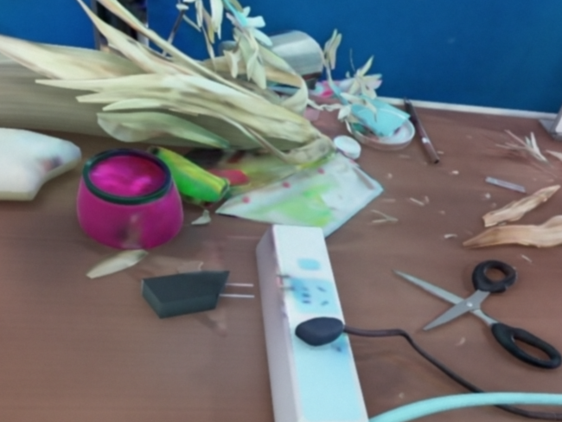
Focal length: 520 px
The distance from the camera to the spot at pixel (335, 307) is 395 millimetres.
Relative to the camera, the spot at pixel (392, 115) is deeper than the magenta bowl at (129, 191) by 264 millimetres.
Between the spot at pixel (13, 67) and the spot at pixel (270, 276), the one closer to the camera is the spot at pixel (270, 276).
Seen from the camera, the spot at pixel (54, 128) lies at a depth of 513 millimetres.
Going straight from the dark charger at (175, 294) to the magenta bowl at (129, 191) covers 98 millimetres.
